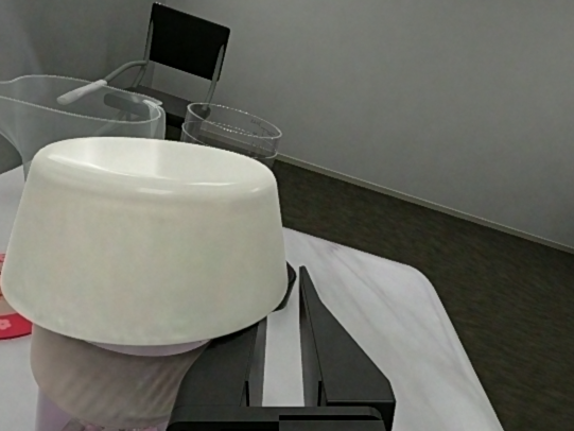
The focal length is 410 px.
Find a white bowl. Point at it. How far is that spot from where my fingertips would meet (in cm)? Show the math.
Where the fingertips would meet: at (283, 277), depth ≈ 19.0 cm
White bowl: at (138, 226), depth ≈ 12.3 cm
Ahead = object depth − fingertip depth = 12.3 − 19.0 = -6.7 cm
Right of the fingertips ≈ -4.4 cm
Down from the fingertips ≈ -2.4 cm
Total distance = √(ahead² + right² + down²) = √((-6.7)² + (-4.4)² + (-2.4)²) = 8.4 cm
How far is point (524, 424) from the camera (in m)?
1.495
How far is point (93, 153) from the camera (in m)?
0.149
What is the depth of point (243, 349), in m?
0.136
